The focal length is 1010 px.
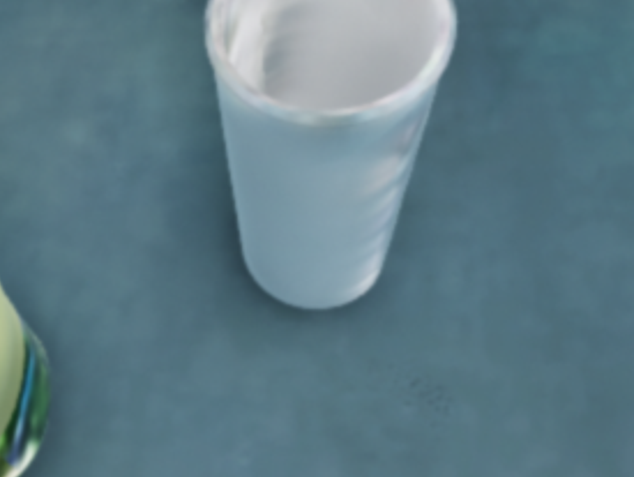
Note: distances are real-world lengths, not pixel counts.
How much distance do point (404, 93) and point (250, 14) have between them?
1.99 inches

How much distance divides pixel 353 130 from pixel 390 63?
5.2 centimetres

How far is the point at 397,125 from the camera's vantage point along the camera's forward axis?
22.7 cm

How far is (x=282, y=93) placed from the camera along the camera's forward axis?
0.935 ft

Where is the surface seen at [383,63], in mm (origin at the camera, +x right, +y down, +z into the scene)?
(17, -46, 268)

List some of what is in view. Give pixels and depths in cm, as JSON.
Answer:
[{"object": "translucent cup", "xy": [310, 206], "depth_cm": 25.2}]

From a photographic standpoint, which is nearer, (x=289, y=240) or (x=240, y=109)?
(x=240, y=109)

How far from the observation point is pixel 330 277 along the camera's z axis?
0.295 metres

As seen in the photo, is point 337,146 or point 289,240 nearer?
point 337,146

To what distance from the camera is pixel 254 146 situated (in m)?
0.235

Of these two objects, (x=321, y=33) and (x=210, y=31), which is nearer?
(x=210, y=31)

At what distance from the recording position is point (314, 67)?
279 mm

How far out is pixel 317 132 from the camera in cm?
21.9

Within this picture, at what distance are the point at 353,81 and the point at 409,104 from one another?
0.065 m

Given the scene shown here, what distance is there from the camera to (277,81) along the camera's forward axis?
27.9cm

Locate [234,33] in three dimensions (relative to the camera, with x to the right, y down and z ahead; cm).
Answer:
(-2.0, -4.9, 24.2)

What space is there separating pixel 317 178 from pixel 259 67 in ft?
0.147

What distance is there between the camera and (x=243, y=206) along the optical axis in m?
0.276
